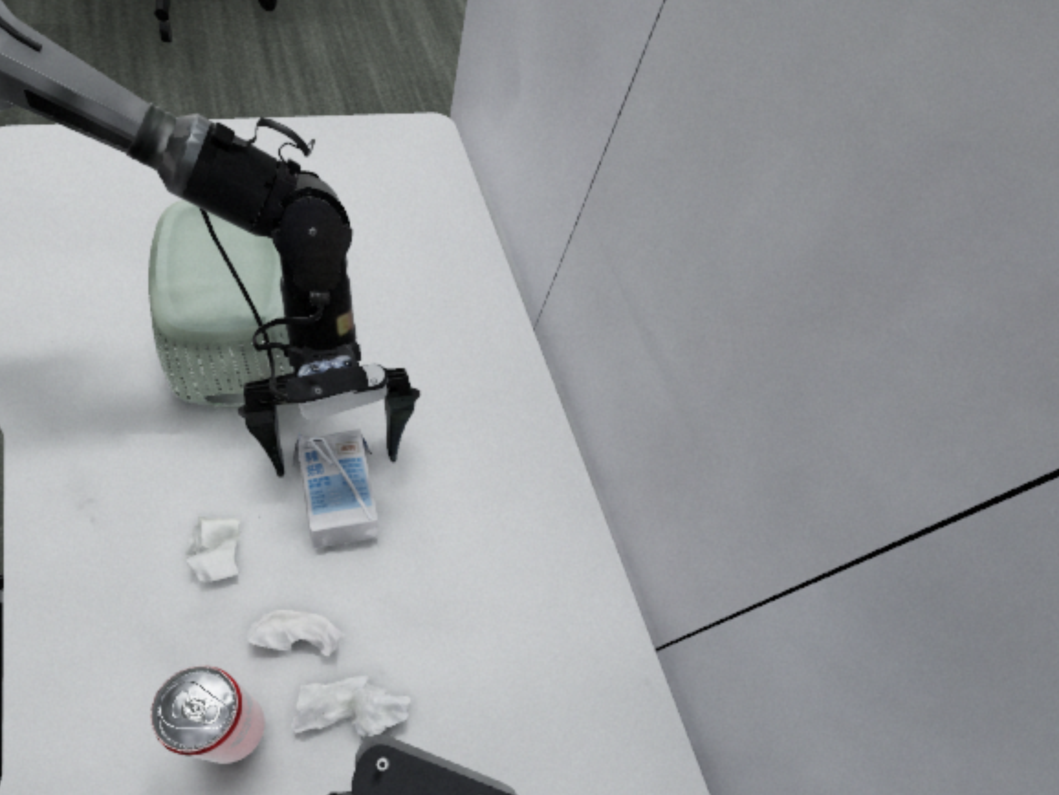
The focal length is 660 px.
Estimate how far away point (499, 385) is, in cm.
76.2
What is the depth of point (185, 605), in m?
0.60
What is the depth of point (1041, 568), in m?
0.30
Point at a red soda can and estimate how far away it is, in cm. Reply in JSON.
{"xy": [215, 718], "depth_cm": 43.2}
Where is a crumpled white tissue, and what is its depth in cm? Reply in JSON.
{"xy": [218, 537], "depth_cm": 62.5}
